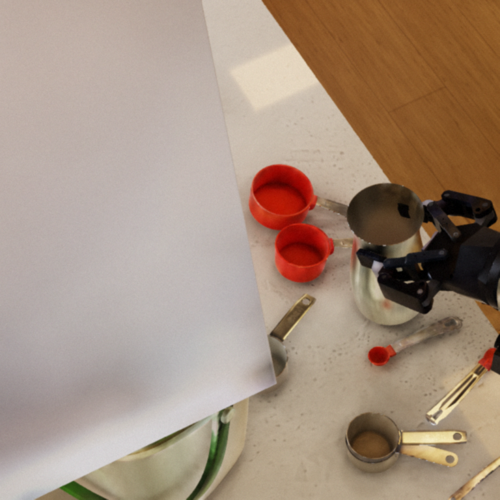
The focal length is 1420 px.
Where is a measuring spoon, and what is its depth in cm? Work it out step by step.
Position in the image: (388, 352)
Edge pixels: (369, 360), (458, 317)
Apparent size = √((458 - 369)² + (360 - 317)²) = 99 px
Physical size ≈ 11.2 cm
Depth = focal length × physical size / apparent size = 1420 × 11.2 / 99 = 160.6 cm
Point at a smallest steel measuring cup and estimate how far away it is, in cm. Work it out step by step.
Position in the image: (372, 427)
Edge pixels: (346, 437), (466, 437)
Apparent size = 466 - 346 = 120 px
Physical size ≈ 12.5 cm
Depth = focal length × physical size / apparent size = 1420 × 12.5 / 120 = 147.9 cm
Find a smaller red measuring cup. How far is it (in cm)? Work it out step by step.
Position in the image: (297, 241)
Edge pixels: (301, 282), (319, 227)
Apparent size = √((319 - 301)² + (282 - 227)²) = 58 px
Physical size ≈ 6.6 cm
Depth = focal length × physical size / apparent size = 1420 × 6.6 / 58 = 161.6 cm
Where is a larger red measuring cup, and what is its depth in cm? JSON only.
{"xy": [270, 198], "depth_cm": 167.9}
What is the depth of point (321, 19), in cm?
309.7
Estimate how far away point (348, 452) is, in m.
1.473
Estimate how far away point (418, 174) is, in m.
2.831
